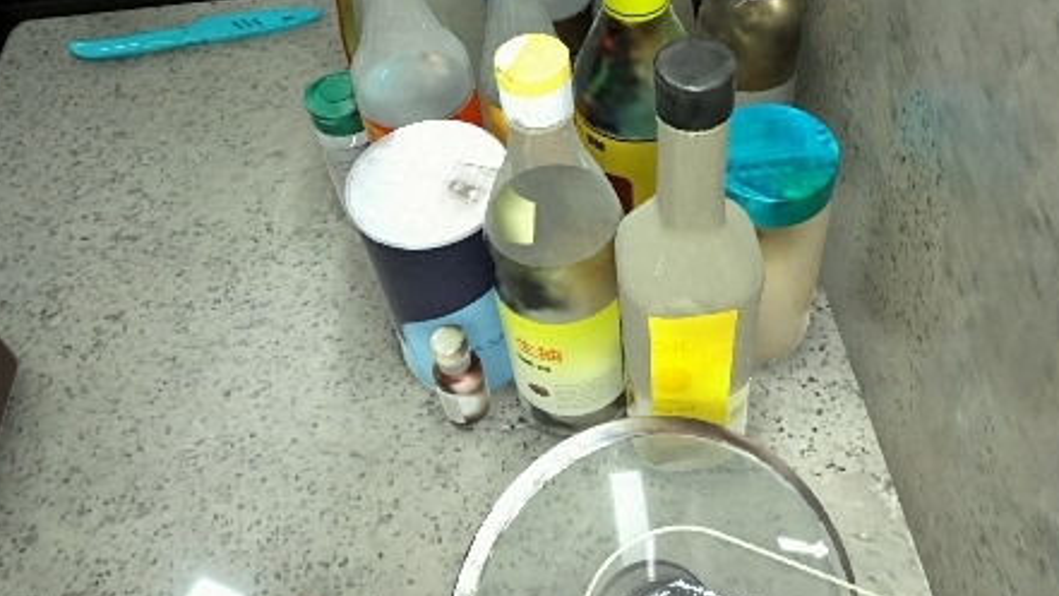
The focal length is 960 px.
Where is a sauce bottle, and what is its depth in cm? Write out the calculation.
Location: (541, 198)
Edge pixels: (483, 235), (617, 233)
Span in the image = √((617 - 483)² + (235 - 233)²) = 134 px
True span ≈ 6.2 cm
Distance from the camera = focal length × true span / span in the image = 960 × 6.2 / 134 = 44.4 cm
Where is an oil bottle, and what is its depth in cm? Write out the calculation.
Location: (683, 287)
Edge pixels: (617, 280), (766, 275)
Span in the image = √((766 - 617)² + (280 - 275)²) = 149 px
True span ≈ 6.5 cm
Distance from the camera = focal length × true span / span in the image = 960 × 6.5 / 149 = 41.9 cm
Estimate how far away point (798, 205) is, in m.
0.464
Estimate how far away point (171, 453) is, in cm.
54.7
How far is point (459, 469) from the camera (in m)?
0.535
